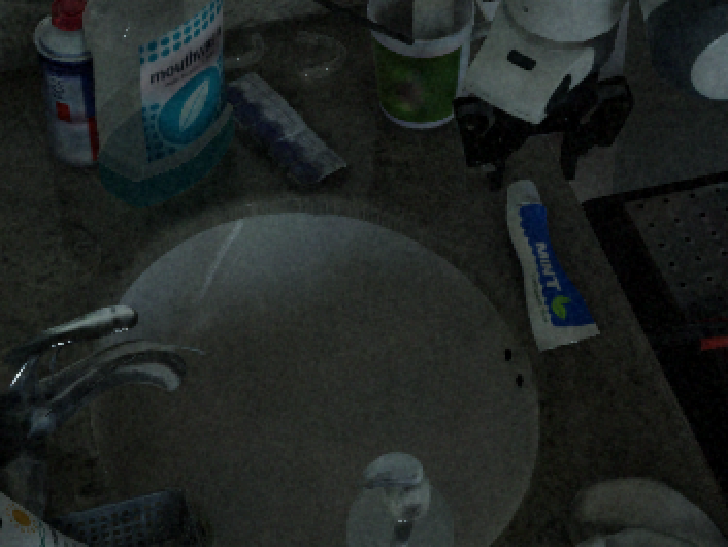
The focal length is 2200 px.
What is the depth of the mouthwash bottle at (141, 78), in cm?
192.9
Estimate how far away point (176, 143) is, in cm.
182.7
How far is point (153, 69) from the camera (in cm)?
175.7
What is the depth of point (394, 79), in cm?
189.7
